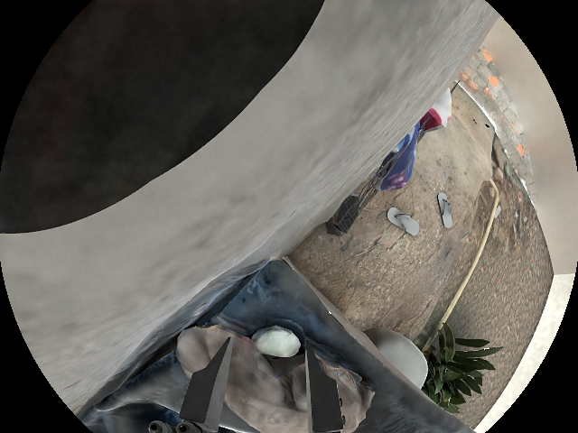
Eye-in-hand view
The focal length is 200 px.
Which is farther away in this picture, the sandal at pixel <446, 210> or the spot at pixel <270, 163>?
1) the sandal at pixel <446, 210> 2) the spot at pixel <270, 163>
1
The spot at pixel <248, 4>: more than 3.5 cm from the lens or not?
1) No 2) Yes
2
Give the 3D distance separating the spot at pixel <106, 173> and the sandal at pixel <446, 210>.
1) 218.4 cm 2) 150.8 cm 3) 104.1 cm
2
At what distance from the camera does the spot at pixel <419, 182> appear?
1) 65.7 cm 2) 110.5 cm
2
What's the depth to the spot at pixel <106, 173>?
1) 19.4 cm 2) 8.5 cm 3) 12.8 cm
2
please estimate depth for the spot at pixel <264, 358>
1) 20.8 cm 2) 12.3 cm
2
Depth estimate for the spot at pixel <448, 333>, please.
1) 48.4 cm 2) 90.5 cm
2
